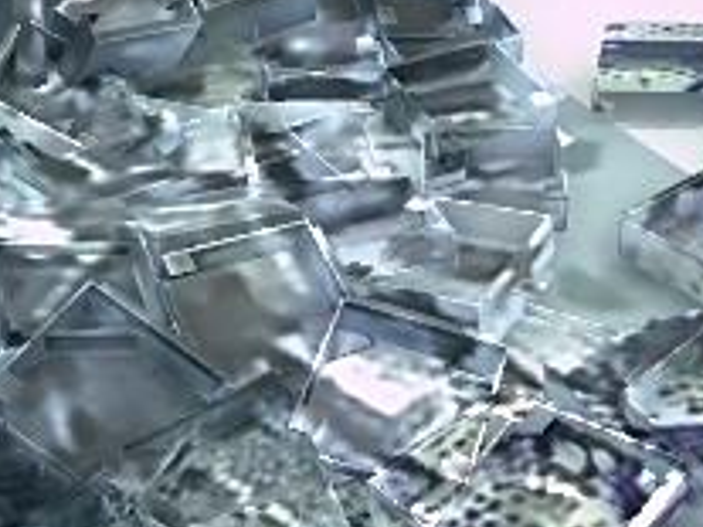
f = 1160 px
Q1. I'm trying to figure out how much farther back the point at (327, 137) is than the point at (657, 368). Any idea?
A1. 0.129 m.

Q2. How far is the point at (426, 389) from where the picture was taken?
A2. 0.289 m.

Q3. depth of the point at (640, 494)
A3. 0.249 m.

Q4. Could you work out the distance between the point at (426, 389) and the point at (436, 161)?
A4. 0.119 m.

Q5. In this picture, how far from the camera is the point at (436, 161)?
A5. 0.389 m.

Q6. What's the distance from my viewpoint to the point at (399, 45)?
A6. 0.452 m.

